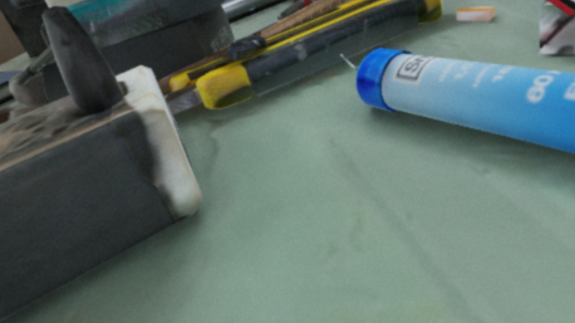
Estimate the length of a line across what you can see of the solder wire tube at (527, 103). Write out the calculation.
Real size ~ 1.9 cm
Edges: (519, 139), (536, 69)
Size in pixels = sqrt((536 - 519)**2 + (139 - 69)**2) = 72 px
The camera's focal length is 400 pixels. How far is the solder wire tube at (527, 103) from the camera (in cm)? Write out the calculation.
Depth = focal length * real size / size in pixels = 400 * 1.9 / 72 = 10.6 cm
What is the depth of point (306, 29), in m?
0.22
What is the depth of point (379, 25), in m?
0.21
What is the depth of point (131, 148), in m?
0.11
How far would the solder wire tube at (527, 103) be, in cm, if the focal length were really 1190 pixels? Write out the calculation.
Depth = focal length * real size / size in pixels = 1190 * 1.9 / 72 = 31.4 cm
